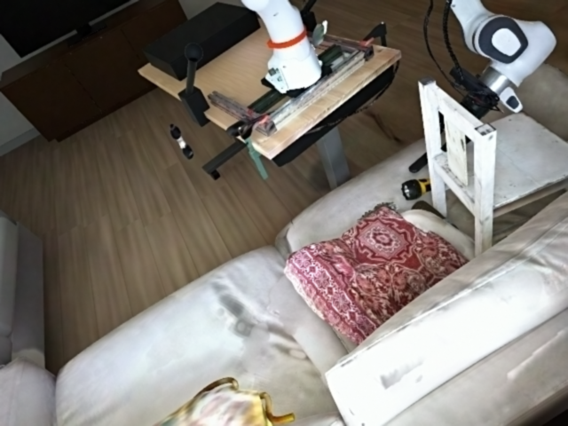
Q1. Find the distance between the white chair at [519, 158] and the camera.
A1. 1.01 metres

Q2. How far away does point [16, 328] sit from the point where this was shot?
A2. 1.80 metres

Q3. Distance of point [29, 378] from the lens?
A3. 1.25 metres

